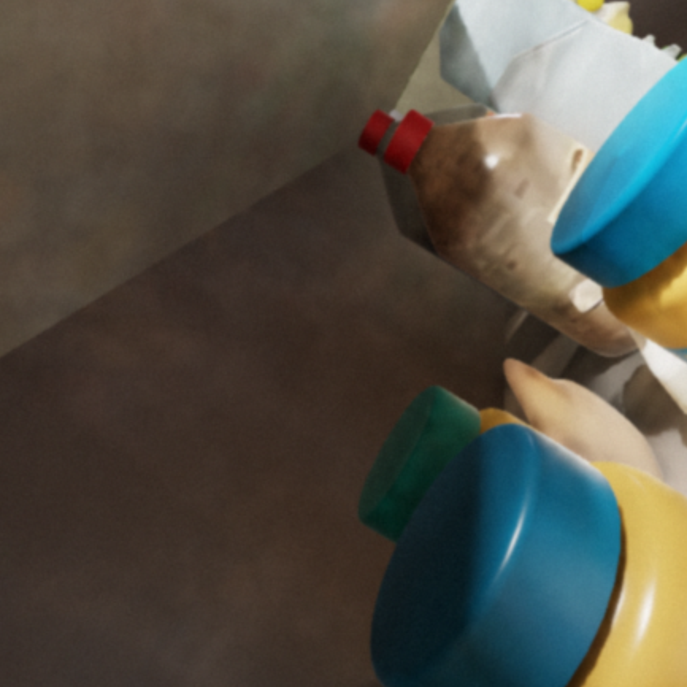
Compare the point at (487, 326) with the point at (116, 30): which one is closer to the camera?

the point at (116, 30)

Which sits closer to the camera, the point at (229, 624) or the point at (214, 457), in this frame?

the point at (229, 624)

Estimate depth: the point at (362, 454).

~48.8 centimetres

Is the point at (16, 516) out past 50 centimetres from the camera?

no

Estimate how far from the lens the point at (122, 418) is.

~39.8 centimetres

